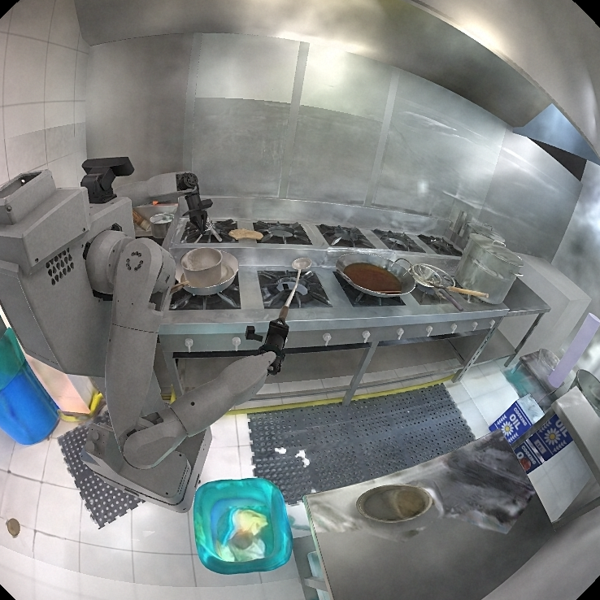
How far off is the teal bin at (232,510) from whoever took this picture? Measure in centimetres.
89.3 centimetres
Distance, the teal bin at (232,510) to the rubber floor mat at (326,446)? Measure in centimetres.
70.7 centimetres
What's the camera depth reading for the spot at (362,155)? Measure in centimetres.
160.8 centimetres
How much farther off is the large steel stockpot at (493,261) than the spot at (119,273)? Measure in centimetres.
82.3 centimetres
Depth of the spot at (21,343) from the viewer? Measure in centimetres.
44.3 centimetres
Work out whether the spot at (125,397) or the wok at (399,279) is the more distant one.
The wok at (399,279)
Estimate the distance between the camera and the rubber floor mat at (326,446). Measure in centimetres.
145.9 centimetres
